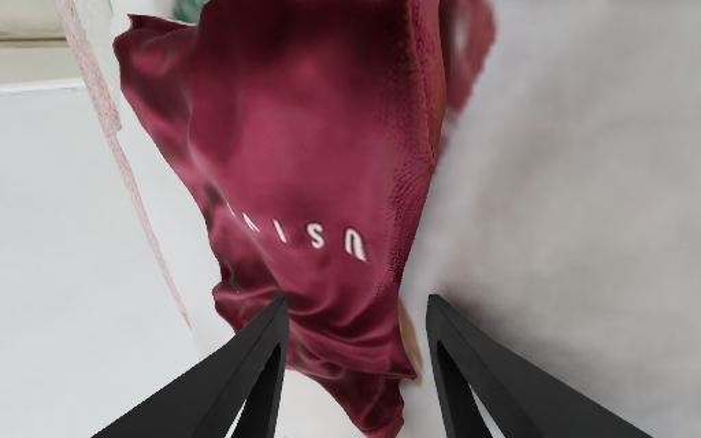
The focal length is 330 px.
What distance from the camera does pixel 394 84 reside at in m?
0.077

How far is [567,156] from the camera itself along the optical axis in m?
0.077

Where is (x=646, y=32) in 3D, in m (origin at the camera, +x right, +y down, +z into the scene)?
(0.056, -0.036, 0.063)

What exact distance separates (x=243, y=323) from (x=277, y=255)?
113 mm

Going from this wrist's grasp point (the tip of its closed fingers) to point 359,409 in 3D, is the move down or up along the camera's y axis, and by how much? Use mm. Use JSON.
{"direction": "down", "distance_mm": 56}

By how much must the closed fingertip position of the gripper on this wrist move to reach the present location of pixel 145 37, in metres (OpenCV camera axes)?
(-0.088, -0.107, 0.024)

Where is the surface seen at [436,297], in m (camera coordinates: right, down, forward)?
(0.027, 0.025, 0.105)

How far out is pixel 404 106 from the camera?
0.269 feet

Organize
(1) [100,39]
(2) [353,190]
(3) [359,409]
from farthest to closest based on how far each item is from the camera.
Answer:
(1) [100,39], (3) [359,409], (2) [353,190]

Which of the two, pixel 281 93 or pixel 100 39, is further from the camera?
pixel 100 39

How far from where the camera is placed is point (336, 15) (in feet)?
0.218

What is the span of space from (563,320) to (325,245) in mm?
69

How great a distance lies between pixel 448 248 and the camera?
104 mm

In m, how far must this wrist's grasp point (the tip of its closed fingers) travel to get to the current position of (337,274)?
0.014

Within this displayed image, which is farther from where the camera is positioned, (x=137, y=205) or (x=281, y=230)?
(x=137, y=205)

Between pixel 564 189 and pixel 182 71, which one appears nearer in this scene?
pixel 564 189

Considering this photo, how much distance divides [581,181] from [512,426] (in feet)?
0.180

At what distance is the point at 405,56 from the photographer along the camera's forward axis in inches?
2.84

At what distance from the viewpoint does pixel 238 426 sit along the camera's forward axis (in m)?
0.088

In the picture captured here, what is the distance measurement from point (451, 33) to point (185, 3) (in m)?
0.134

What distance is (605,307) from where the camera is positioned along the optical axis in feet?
0.246

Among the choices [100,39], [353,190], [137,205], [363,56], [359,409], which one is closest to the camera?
[363,56]

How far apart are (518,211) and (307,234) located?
6.3 centimetres

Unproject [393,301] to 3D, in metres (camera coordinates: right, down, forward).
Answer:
(0.017, 0.033, 0.130)

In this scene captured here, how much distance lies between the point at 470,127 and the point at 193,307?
0.356 meters

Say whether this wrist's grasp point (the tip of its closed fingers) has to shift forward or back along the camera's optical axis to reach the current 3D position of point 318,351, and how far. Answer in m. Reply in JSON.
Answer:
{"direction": "forward", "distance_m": 0.034}

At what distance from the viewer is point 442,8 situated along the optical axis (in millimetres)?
84
